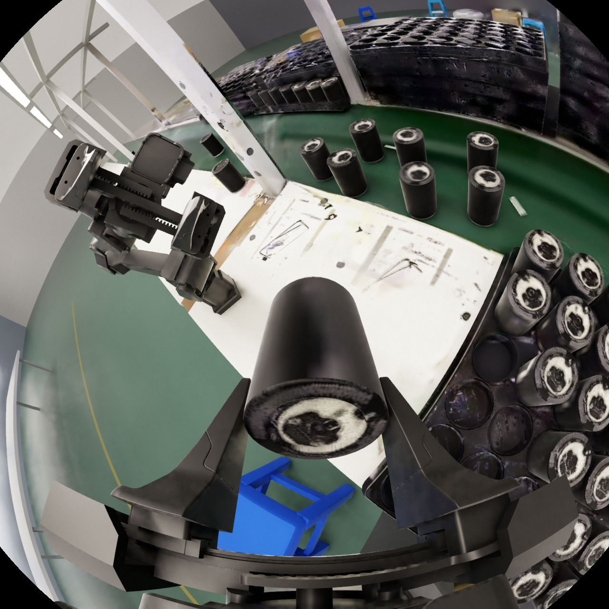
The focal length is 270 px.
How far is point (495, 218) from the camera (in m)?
0.359
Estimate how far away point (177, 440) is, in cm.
135.1
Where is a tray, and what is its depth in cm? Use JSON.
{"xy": [374, 80], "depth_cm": 54.1}
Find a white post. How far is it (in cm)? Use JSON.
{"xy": [243, 143], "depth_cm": 49.1}
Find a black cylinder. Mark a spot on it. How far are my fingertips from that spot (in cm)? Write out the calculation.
Where the fingertips would meet: pixel (311, 384), depth: about 12.5 cm
Black cylinder: pixel (284, 412), depth: about 10.1 cm
Forward = object depth - fingertip depth = 10.1 - 12.5 = -2.4 cm
Right of the fingertips: about -1.1 cm
Down from the fingertips: about 0.5 cm
Distance = sqrt(forward^2 + right^2 + down^2) = sqrt((-2.4)^2 + (-1.1)^2 + 0.5^2) = 2.7 cm
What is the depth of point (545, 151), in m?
0.362
